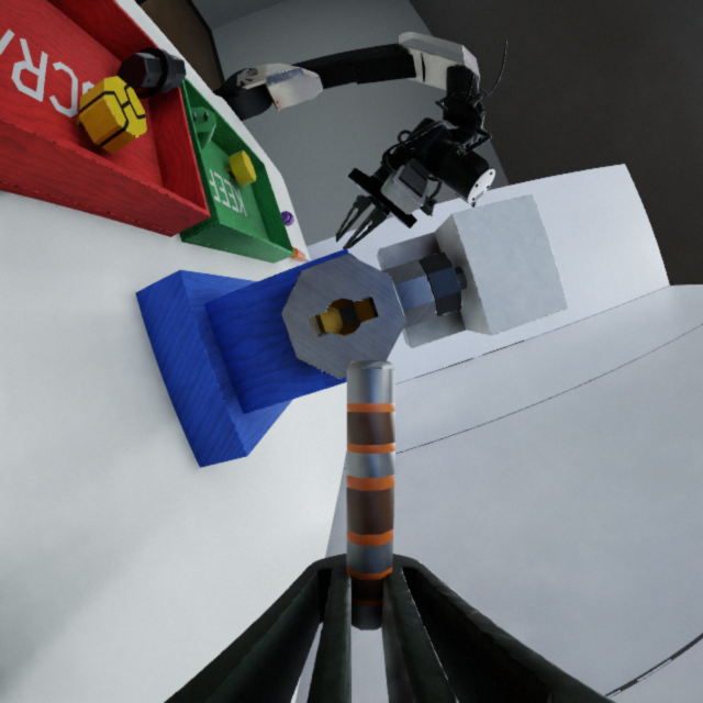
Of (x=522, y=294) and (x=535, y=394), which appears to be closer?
(x=522, y=294)

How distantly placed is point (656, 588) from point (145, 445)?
0.293 meters

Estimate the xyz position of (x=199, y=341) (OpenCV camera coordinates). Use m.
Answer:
(-0.072, -0.005, 0.156)

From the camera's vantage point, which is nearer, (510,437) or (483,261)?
(483,261)

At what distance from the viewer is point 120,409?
0.408 ft

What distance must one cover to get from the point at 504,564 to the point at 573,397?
1.021 feet

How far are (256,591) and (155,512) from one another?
0.087 metres

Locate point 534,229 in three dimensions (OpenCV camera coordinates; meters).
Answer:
(0.077, -0.052, 0.130)

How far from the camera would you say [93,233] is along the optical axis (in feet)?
0.427

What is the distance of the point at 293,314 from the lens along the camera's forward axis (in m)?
0.130

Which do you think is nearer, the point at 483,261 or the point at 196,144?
the point at 483,261

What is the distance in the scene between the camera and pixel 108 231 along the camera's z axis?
142 millimetres

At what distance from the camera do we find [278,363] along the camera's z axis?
0.557 ft

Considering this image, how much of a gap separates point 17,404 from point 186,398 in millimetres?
90

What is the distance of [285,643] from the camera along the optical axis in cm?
3.5

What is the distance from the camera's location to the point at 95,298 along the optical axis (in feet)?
0.410

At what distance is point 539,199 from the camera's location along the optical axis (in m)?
0.823

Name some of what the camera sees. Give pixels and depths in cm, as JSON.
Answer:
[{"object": "long grey fixture", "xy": [319, 326], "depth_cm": 15.1}, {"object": "plain yellow cap", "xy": [238, 162], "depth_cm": 34.0}, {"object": "patterned yellow cap", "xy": [105, 103], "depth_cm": 10.6}, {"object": "black faceted cylinder", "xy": [144, 67], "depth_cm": 14.1}, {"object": "pin", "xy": [363, 528], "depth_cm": 5.3}]
